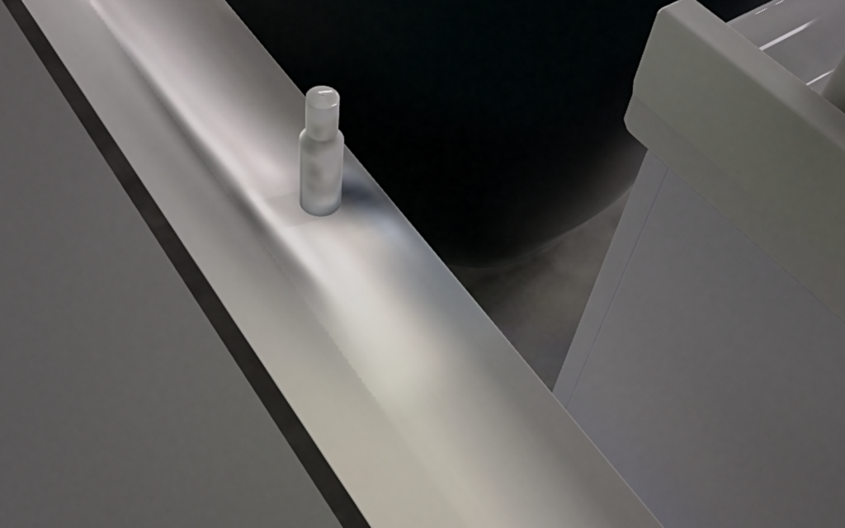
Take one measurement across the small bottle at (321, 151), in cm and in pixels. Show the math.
Real size ≈ 3.7 cm
Opposite edges: (298, 151), (343, 151)
Apparent size = 343 - 298 = 45 px
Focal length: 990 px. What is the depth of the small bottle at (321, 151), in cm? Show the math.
Depth = focal length * real size / apparent size = 990 * 3.7 / 45 = 81.4 cm
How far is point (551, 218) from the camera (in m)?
1.261
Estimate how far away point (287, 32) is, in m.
1.138
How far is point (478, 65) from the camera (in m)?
0.947
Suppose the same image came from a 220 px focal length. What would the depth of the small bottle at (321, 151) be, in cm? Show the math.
Depth = focal length * real size / apparent size = 220 * 3.7 / 45 = 18.1 cm
